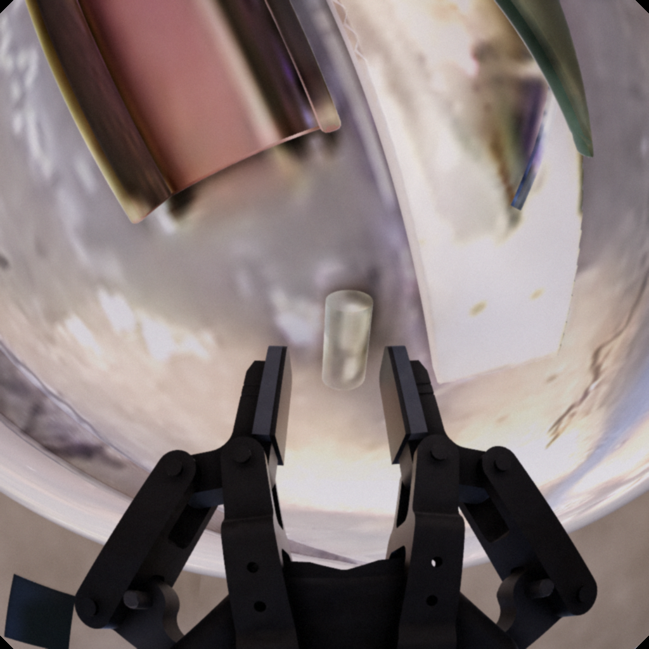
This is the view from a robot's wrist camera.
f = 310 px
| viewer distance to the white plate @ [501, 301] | 9.5 centimetres |
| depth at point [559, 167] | 6.3 centimetres |
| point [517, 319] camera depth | 10.0 centimetres |
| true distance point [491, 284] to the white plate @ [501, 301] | 1.0 centimetres |
